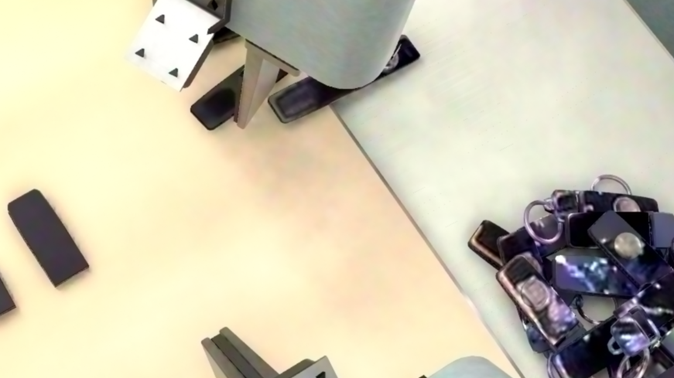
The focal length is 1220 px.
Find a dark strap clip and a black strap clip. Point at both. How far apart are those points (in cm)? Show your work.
Dark strap clip: at (611, 243), depth ≈ 62.6 cm
Black strap clip: at (559, 209), depth ≈ 64.1 cm
Offset across the image ≈ 3.0 cm
Depth offset = 64.1 − 62.6 = 1.5 cm
Total distance = √(offset across the image² + depth offset²) = √(3.0² + 1.5²) = 3.4 cm
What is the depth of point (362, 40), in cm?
46.5
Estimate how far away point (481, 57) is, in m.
0.70
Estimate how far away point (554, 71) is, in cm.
70.4
